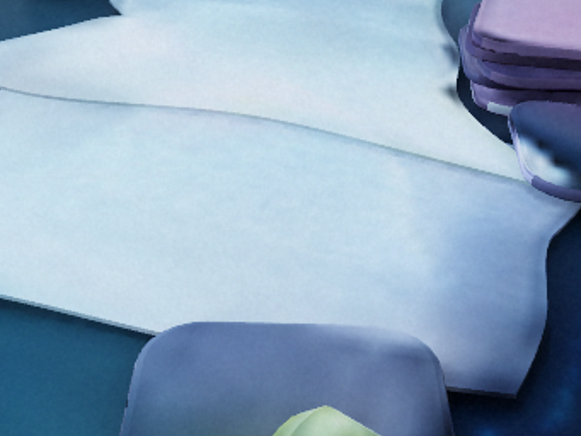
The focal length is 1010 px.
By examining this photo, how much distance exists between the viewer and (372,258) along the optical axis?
0.865 ft

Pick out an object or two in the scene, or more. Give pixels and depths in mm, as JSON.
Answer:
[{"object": "white sheet", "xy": [351, 212], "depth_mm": 285}, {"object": "white wipe", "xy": [290, 26], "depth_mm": 412}]

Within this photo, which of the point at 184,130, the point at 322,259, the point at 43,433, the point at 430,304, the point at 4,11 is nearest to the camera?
the point at 43,433

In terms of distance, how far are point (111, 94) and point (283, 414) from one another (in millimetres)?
181

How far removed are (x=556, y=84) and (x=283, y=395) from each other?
184 millimetres

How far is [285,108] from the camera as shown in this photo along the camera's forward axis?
0.343 m

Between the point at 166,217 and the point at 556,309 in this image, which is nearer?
the point at 556,309

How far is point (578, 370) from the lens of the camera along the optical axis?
229mm

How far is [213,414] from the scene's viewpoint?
0.665ft

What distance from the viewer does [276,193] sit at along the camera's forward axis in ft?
0.961

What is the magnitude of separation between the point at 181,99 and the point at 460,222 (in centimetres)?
11.7

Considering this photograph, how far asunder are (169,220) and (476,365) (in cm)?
9.7

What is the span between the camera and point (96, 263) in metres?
0.257

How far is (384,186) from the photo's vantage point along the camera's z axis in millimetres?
299

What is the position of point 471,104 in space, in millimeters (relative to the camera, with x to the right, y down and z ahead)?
(64, -40, 359)

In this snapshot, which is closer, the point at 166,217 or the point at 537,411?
the point at 537,411

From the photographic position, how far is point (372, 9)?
433 millimetres

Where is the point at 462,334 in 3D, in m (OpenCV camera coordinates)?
(0.039, 0.027, 0.232)
